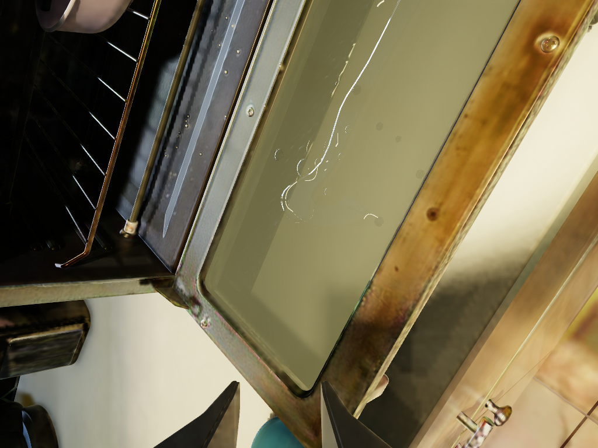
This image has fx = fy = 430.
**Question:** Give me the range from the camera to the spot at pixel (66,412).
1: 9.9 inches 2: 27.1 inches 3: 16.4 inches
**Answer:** 2: 27.1 inches

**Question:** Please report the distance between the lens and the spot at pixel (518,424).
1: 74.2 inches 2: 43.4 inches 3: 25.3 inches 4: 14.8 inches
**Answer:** 2: 43.4 inches

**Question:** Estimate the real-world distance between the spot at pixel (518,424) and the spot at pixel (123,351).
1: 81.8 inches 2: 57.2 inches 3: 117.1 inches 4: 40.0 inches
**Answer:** 4: 40.0 inches

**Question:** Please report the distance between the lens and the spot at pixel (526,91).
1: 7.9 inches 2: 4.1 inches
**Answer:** 1: 7.9 inches

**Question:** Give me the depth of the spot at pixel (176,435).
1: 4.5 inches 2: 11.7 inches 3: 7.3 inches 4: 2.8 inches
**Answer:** 1: 4.5 inches

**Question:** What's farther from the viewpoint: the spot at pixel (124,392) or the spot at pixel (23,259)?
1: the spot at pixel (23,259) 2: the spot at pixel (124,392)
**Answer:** 2: the spot at pixel (124,392)

